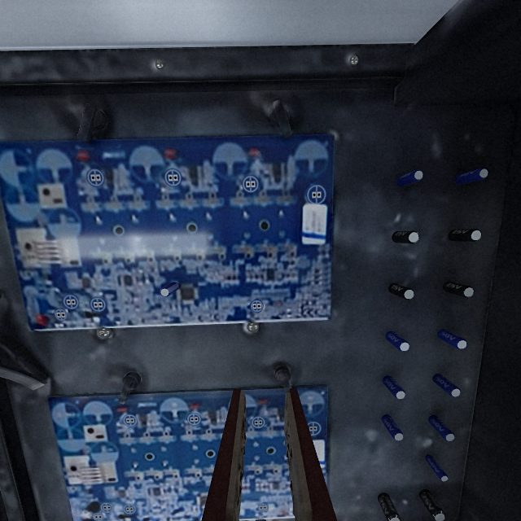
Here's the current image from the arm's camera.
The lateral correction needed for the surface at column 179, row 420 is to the left.
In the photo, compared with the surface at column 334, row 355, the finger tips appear lower.
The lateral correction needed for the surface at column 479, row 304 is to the right.
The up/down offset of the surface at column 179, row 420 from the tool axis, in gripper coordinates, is 2.4 cm down.
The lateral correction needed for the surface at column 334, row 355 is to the right.
